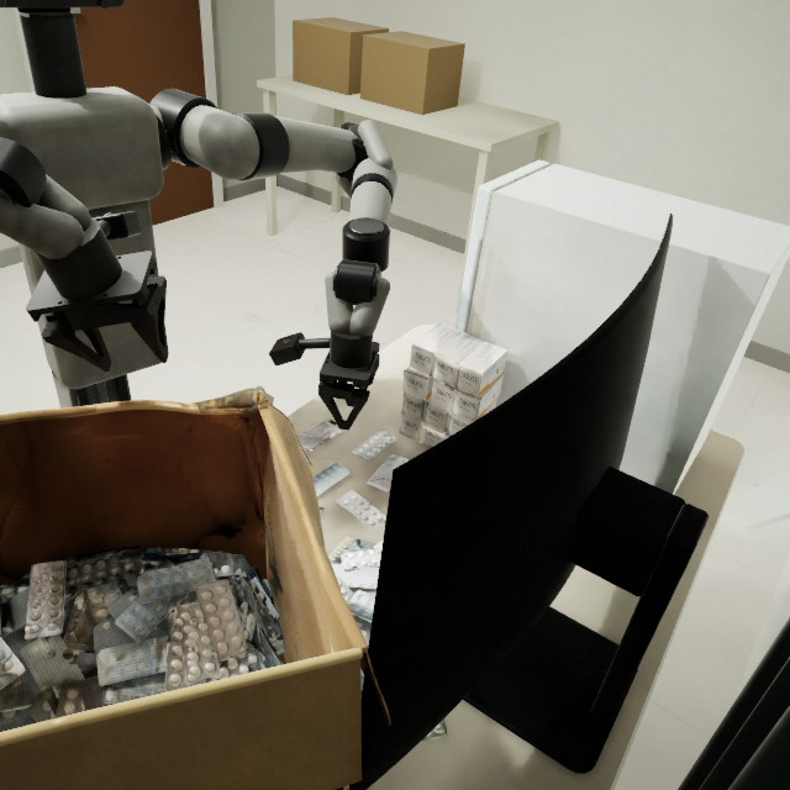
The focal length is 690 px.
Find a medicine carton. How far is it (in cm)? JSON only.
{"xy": [426, 342], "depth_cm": 106.0}
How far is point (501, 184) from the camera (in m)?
1.00
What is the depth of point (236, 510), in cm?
75.0
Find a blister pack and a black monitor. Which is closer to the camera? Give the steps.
Blister pack: at (154, 585), depth ≈ 71.3 cm
Black monitor: at (477, 633), depth ≈ 56.3 cm
Depths: 56.3 < 71.3
Closer: black monitor
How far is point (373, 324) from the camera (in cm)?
89.9
